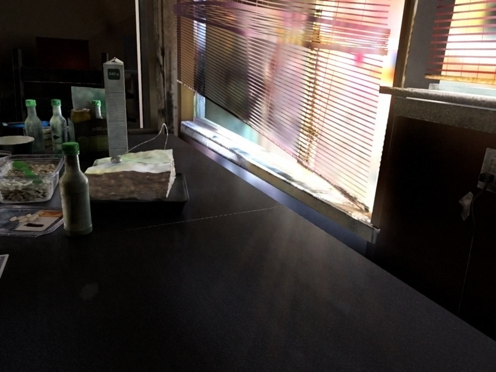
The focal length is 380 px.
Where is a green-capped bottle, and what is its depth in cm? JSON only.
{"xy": [70, 185], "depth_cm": 65.1}
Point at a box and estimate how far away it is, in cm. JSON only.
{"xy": [112, 68], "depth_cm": 92.1}
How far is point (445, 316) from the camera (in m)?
0.521
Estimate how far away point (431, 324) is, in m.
0.501
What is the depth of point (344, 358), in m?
0.436
